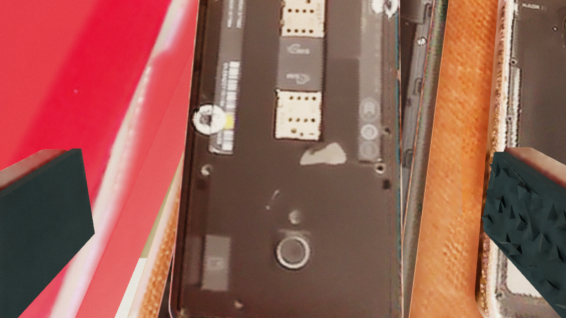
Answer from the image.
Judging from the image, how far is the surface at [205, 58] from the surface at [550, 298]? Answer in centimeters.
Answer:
about 12.2cm
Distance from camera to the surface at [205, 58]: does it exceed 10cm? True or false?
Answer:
true
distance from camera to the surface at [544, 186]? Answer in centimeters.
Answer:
about 7.3cm
